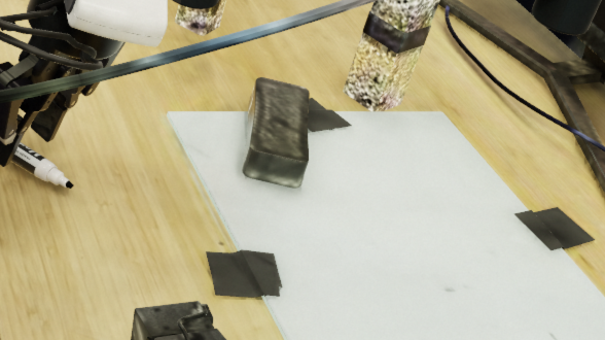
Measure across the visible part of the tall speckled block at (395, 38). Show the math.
Physical span ~ 6.1 cm
Edges: (363, 27), (421, 48)
Span in pixels = sqrt((421 - 363)**2 + (48 - 27)**2) = 62 px
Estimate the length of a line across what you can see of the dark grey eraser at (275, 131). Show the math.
Physical span ~ 5.5 cm
Edges: (247, 129), (307, 135)
Span in pixels = sqrt((307 - 247)**2 + (135 - 129)**2) = 60 px
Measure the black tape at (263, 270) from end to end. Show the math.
Physical span ~ 5.2 cm
Edges: (212, 275), (278, 272)
Span in pixels = sqrt((278 - 212)**2 + (275 - 272)**2) = 66 px
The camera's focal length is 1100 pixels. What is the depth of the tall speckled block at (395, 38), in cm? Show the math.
Depth = focal length * physical span / span in pixels = 1100 * 6.1 / 62 = 108.2 cm
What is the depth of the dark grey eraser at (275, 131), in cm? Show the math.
Depth = focal length * physical span / span in pixels = 1100 * 5.5 / 60 = 100.8 cm
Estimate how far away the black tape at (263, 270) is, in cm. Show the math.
Depth = focal length * physical span / span in pixels = 1100 * 5.2 / 66 = 86.7 cm
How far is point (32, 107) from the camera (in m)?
0.818
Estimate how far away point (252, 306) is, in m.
0.804
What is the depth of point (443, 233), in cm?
92.8
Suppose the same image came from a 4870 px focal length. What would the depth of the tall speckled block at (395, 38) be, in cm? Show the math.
Depth = focal length * physical span / span in pixels = 4870 * 6.1 / 62 = 479.1 cm
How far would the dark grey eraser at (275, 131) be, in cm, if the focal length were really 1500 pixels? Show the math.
Depth = focal length * physical span / span in pixels = 1500 * 5.5 / 60 = 137.5 cm
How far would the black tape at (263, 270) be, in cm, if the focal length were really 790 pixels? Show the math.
Depth = focal length * physical span / span in pixels = 790 * 5.2 / 66 = 62.2 cm
